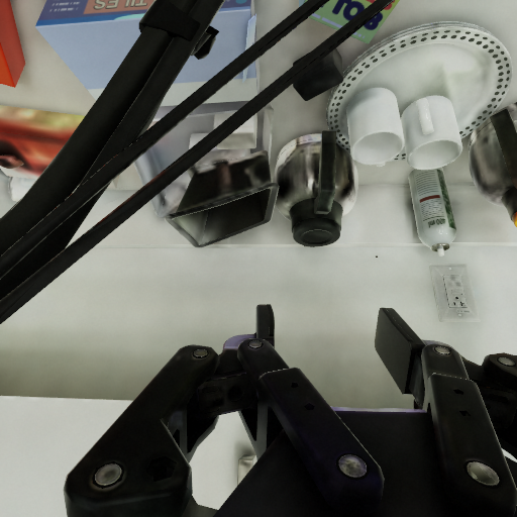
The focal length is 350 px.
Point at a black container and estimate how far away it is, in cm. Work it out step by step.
Location: (232, 198)
Endpoints: (165, 221), (277, 183)
Apparent size = sqrt((277 - 165)^2 + (221 - 183)^2) = 118 px
True size ≈ 19.9 cm
Depth = focal length * true size / apparent size = 350 * 19.9 / 118 = 59.0 cm
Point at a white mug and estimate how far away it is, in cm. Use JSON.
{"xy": [423, 121], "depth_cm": 48.9}
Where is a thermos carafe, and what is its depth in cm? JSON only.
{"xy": [310, 162], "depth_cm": 61.2}
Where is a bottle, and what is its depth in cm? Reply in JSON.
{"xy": [441, 224], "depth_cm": 66.0}
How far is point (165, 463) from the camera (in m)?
0.075
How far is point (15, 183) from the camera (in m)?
0.769
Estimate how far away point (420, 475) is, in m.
0.075
